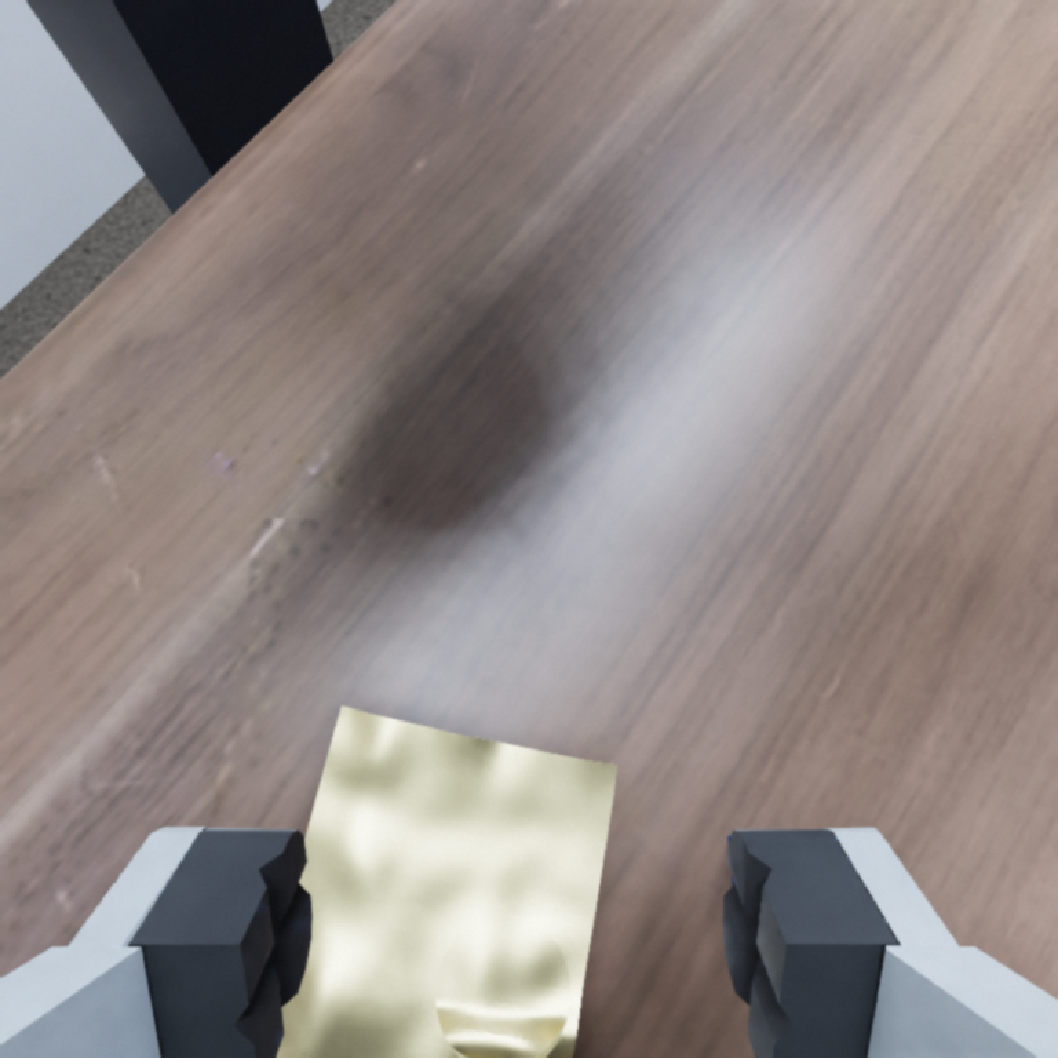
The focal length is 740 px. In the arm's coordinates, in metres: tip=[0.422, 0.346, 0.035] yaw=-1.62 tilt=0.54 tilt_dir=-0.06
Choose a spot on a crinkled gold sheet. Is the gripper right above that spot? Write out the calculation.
Crinkled gold sheet: at (475, 981)
Going straight down, the gripper lands at: (521, 781)
Offset right in the image ≈ -0.012 m
Offset up in the image ≈ -0.049 m
Image right, in the arm's axes = (cos(yaw), sin(yaw)) = (cos(-1.62), sin(-1.62)) = (-0.049, -0.999)
Image up, in the arm's axes = (-sin(yaw), cos(yaw)) = (0.999, -0.049)
Move = offset right · image right + offset up · image up = -0.012 · (-0.049, -0.999) + (-0.049) · (0.999, -0.049) = (-0.048, 0.014) m
Goal = tip + move = (0.422, 0.346) + (-0.048, 0.014) = (0.374, 0.360) m
Distance to move = √((-0.048)² + 0.014²) = 0.050 m
Lined up (within 0.02 m)? 0.050 ≥ 0.02, so no
